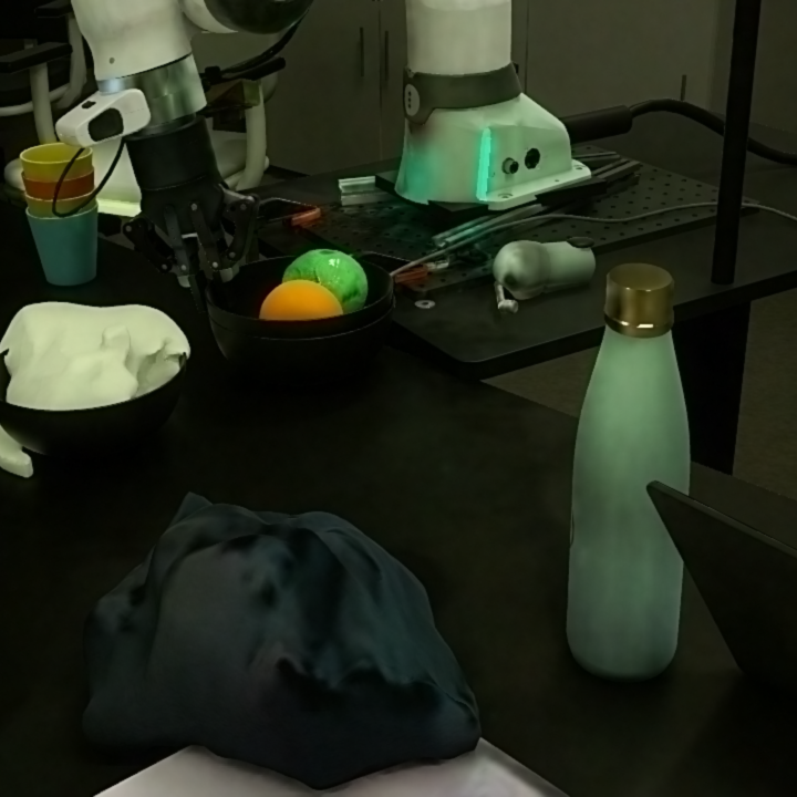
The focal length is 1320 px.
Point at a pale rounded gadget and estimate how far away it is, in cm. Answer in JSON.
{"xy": [559, 265], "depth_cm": 129.5}
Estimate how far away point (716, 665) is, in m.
0.813
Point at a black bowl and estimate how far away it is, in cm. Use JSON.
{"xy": [45, 434], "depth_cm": 104.7}
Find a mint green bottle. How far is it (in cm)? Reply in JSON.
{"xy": [606, 555], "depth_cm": 76.1}
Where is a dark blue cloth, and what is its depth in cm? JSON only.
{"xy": [250, 592], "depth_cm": 71.6}
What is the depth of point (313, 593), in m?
0.723
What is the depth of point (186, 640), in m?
0.719
